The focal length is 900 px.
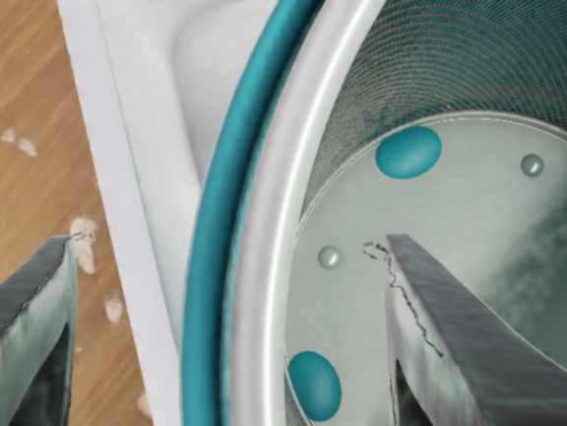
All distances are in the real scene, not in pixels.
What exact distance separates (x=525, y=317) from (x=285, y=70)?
11.44 inches

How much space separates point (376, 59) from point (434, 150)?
7.10 inches

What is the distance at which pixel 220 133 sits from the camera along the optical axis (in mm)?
145

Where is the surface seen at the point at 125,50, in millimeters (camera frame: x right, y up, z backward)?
(-53, 54, -302)

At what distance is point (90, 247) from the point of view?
430 mm

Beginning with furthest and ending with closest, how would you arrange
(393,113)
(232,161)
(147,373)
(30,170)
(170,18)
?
(30,170) → (170,18) → (393,113) → (147,373) → (232,161)

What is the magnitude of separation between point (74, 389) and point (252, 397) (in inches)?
12.26

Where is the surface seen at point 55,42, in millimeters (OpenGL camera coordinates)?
(-111, 82, -437)

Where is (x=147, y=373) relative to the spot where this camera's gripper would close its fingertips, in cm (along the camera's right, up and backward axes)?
(-3.4, -3.9, -15.7)

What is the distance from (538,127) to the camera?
0.42 m

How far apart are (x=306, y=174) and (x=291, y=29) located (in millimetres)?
25

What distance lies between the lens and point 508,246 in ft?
1.35

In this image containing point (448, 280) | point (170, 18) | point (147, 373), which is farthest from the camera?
point (170, 18)

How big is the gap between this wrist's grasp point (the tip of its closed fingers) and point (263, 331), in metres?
0.03

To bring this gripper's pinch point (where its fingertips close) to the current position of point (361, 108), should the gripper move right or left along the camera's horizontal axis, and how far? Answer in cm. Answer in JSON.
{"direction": "right", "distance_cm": 3.1}

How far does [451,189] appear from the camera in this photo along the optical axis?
41.1cm

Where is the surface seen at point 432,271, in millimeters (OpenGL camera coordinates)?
(15, -6, -91)

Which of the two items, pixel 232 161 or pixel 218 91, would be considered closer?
pixel 232 161

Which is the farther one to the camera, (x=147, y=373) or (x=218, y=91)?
(x=218, y=91)

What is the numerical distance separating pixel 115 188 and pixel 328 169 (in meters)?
0.12

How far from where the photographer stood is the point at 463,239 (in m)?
0.41

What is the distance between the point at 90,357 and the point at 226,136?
30.4 cm

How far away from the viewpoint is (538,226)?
0.41 m

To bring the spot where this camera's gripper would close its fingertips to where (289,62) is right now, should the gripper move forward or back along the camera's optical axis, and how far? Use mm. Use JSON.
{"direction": "forward", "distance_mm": 43}

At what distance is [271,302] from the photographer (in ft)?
0.44

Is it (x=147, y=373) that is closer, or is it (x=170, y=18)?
(x=147, y=373)

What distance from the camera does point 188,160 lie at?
1.338ft
